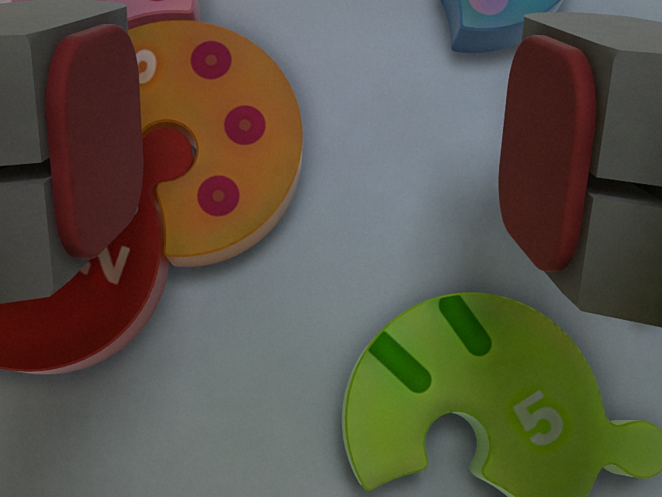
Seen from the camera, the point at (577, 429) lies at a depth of 17 cm.
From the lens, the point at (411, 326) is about 17 cm away.
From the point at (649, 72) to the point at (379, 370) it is 8 cm.
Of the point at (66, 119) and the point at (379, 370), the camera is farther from the point at (379, 370).
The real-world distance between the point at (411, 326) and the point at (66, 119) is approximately 9 cm.
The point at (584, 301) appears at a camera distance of 11 cm.
